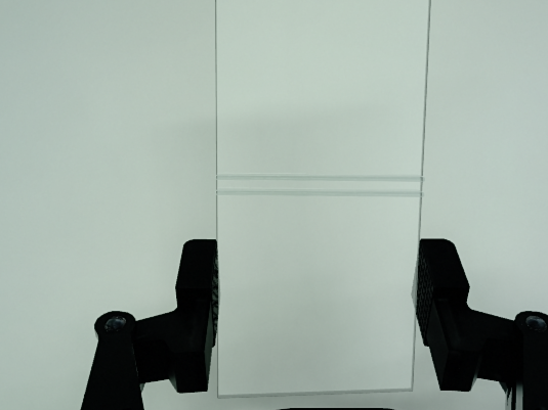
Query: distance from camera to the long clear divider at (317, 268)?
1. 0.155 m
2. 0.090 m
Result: 1
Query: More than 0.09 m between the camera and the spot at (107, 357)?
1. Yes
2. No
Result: 1
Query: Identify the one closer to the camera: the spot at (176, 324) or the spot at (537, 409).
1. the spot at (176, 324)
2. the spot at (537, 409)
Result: 2
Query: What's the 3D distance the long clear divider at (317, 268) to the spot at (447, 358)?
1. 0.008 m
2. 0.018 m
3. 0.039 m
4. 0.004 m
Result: 3
